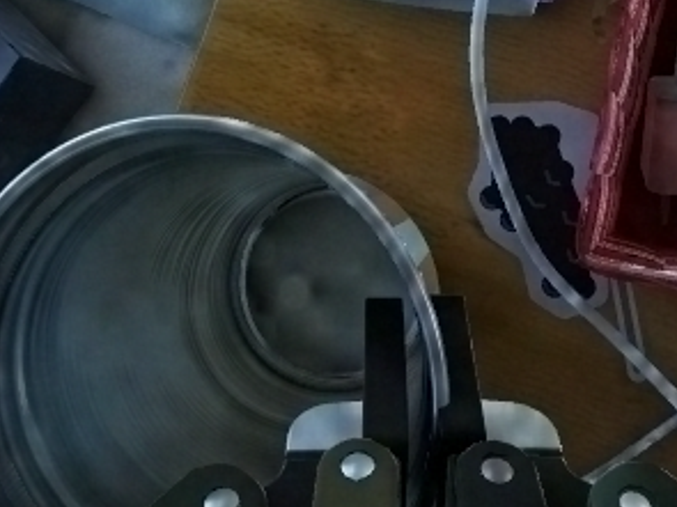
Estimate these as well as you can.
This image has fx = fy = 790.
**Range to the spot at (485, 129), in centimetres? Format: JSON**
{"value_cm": 17.7}

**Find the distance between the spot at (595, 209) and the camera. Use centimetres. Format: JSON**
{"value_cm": 16.7}

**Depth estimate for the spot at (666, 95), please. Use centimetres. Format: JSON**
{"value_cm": 20.7}

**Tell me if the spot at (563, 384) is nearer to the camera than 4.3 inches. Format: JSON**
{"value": false}

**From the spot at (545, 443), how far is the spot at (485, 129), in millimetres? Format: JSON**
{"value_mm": 78}

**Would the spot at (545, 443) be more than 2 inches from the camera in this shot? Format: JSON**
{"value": true}

